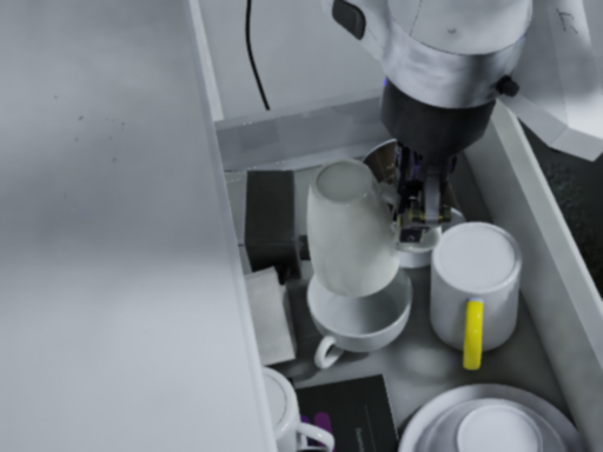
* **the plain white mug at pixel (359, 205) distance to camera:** 778 millimeters
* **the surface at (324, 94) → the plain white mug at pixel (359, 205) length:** 1255 millimeters
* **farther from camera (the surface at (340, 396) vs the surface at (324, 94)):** the surface at (324, 94)
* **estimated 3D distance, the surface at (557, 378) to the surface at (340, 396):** 198 millimeters
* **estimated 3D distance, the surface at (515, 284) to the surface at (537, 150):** 1187 millimeters
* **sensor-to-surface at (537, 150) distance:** 2087 millimeters
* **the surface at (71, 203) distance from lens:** 905 millimeters
